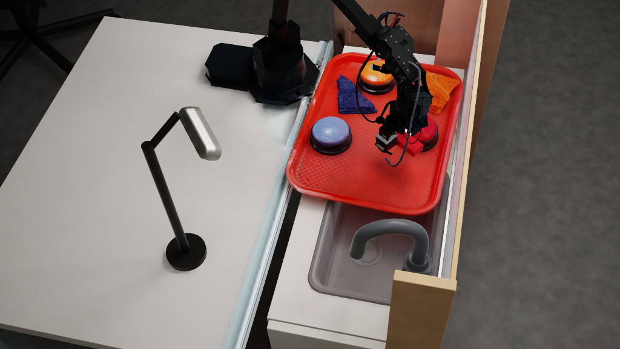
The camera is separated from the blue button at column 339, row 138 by 4.2 feet.
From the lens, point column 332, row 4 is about 8.9 feet away.
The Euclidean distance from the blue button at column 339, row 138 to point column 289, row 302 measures 1.1 feet.
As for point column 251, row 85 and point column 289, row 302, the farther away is point column 251, row 85.
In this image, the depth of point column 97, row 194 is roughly 4.2 feet.
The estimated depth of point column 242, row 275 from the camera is 3.8 feet.
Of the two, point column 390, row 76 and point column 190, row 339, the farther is point column 390, row 76.
